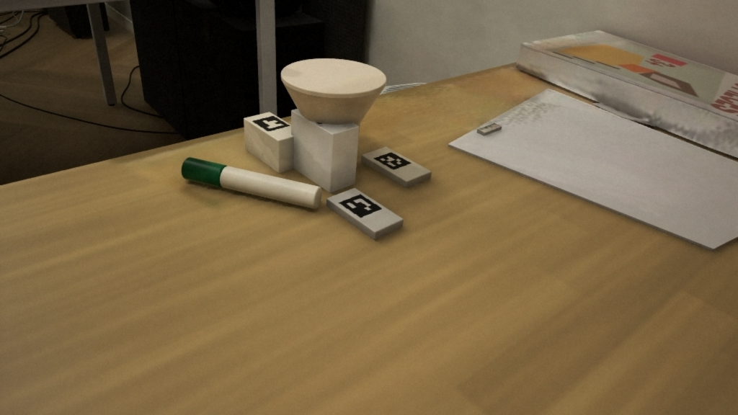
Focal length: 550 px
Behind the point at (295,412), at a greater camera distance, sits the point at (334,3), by 48 inches.
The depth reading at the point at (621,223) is 19 inches.
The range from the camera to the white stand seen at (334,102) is 18 inches.
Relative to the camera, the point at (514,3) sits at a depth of 43 inches.
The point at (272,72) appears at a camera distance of 52 inches.
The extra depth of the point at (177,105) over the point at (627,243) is 60 inches.
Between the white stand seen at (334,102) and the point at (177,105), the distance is 66 inches.
